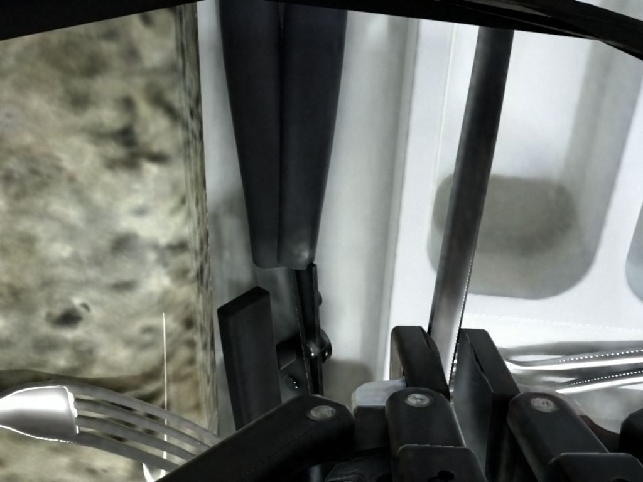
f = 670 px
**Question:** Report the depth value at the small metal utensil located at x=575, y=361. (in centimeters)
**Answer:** 28.1 centimeters

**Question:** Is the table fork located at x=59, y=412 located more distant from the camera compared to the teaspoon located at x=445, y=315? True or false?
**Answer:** true

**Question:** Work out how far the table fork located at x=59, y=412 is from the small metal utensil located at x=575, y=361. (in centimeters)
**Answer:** 20.3 centimeters

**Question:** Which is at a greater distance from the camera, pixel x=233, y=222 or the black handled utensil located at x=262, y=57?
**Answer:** pixel x=233, y=222

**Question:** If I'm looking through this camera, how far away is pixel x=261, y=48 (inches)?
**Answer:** 8.8 inches

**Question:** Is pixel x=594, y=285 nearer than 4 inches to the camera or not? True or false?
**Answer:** false

